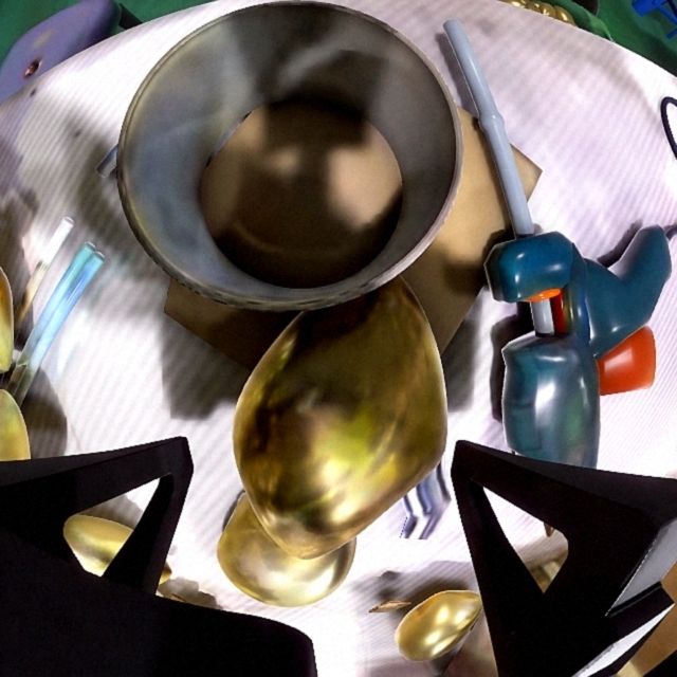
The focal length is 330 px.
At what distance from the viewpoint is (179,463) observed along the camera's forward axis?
9.2 centimetres

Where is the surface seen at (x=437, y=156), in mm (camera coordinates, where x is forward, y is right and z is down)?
(78, 27, -50)

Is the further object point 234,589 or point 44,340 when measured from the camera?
point 234,589

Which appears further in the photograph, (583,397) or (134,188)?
(583,397)

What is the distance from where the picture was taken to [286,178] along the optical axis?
11.9 centimetres

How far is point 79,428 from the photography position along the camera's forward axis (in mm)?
141

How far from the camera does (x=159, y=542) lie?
73mm

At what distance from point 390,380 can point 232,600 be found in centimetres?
20.5

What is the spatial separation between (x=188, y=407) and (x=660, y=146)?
0.340 metres

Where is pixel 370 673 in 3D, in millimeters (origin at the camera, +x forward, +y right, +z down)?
(208, 32, 334)

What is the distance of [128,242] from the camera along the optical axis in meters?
0.124

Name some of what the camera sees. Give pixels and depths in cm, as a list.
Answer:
- tape core (174,147): 8.7 cm
- glue stick (66,223): 11.3 cm
- gold ornament (349,442): 9.0 cm

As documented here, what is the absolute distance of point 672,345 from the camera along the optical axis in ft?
0.500

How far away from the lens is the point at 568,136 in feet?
0.404

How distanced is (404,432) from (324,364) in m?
0.032

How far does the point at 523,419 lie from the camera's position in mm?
119

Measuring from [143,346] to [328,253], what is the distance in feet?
0.308

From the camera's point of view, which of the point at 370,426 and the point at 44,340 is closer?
the point at 370,426
